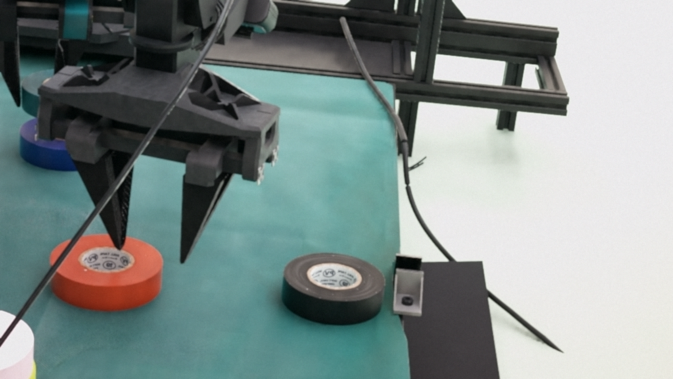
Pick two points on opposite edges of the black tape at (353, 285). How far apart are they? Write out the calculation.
Real size ≈ 6.9 cm
Edges: (282, 283), (383, 294)
Size in the image = √((383 - 282)² + (294 - 283)²) = 102 px
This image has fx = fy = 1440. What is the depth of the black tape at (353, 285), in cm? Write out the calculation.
Depth = focal length · real size / size in the image = 1440 · 6.9 / 102 = 97.4 cm
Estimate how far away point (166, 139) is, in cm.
91.3
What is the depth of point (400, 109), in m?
1.447
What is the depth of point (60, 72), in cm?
93.5
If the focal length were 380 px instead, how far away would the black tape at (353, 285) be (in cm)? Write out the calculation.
Depth = focal length · real size / size in the image = 380 · 6.9 / 102 = 25.7 cm
